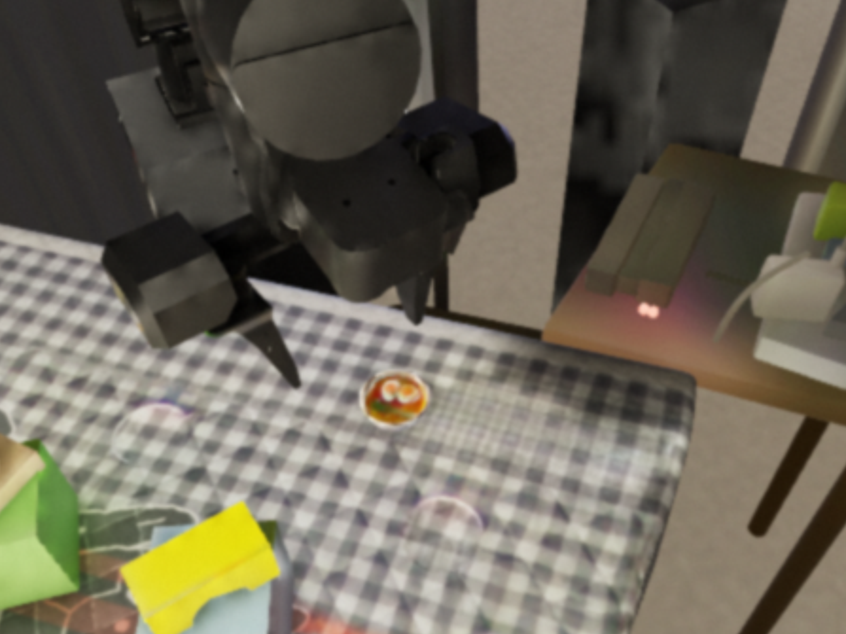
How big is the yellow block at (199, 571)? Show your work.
Real size ~ 5.9 cm
Endpoints: (138, 607), (263, 535)
Apparent size = sqrt((263 - 138)**2 + (607 - 535)**2) = 144 px
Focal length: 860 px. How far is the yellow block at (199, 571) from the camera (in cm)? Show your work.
Depth = focal length * real size / apparent size = 860 * 5.9 / 144 = 35.2 cm
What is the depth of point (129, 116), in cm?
73.0
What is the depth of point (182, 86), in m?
0.697
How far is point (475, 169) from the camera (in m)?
0.334
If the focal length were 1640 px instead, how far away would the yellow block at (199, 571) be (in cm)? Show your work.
Depth = focal length * real size / apparent size = 1640 * 5.9 / 144 = 67.2 cm
